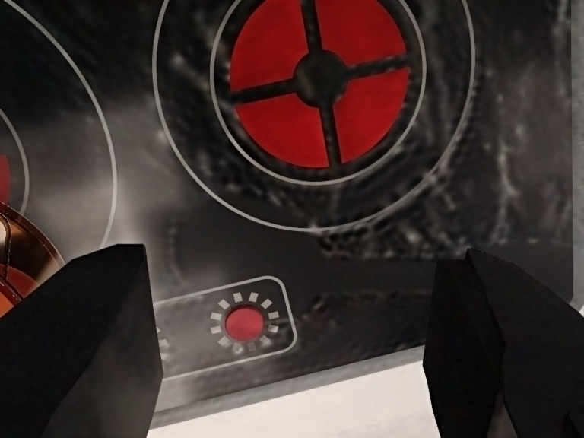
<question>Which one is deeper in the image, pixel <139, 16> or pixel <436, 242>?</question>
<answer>pixel <436, 242></answer>
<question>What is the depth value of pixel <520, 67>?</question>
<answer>roughly 15 cm</answer>
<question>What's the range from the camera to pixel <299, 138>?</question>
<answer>roughly 15 cm</answer>
